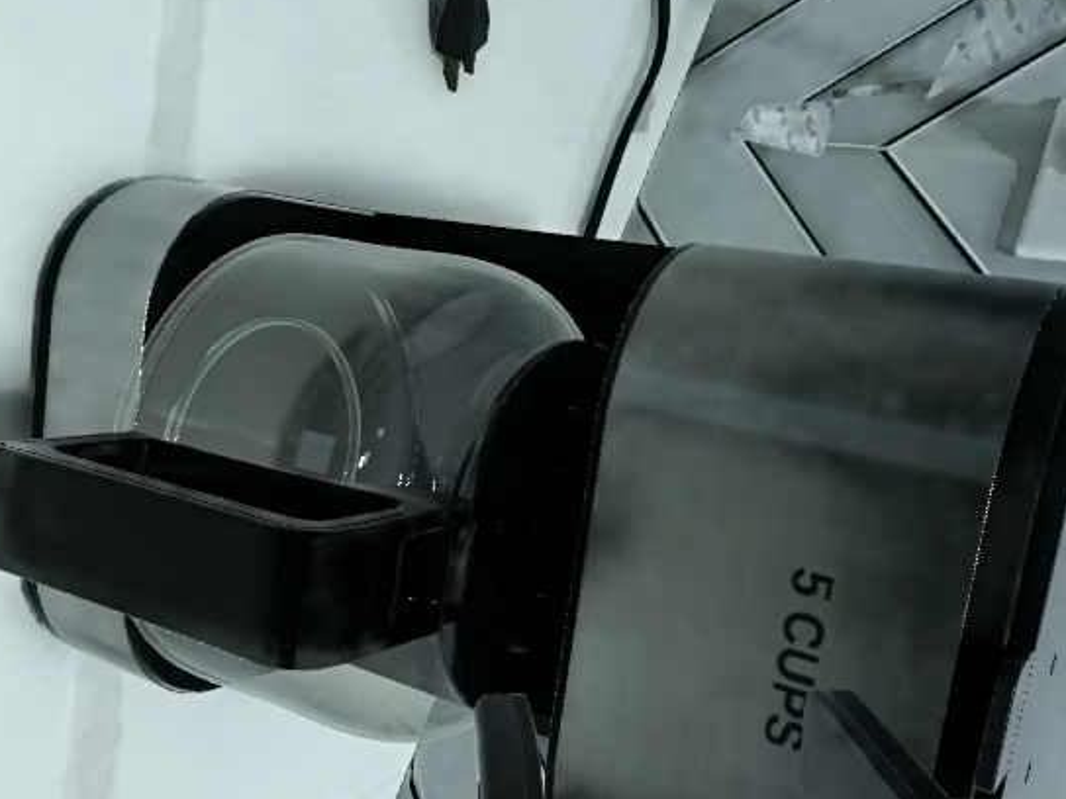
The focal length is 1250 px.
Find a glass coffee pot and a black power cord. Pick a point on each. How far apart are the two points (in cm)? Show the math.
Glass coffee pot: pixel (332, 455), depth: about 26.4 cm
Black power cord: pixel (469, 26), depth: about 44.3 cm
Gap across the image: about 16.0 cm
Depth gap = 44.3 - 26.4 = 17.9 cm
Total distance = sqrt(gap across the image^2 + depth gap^2) = sqrt(16.0^2 + 17.9^2) = 24.0 cm
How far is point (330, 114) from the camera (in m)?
0.418
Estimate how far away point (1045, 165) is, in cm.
52.8
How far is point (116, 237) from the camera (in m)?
0.322
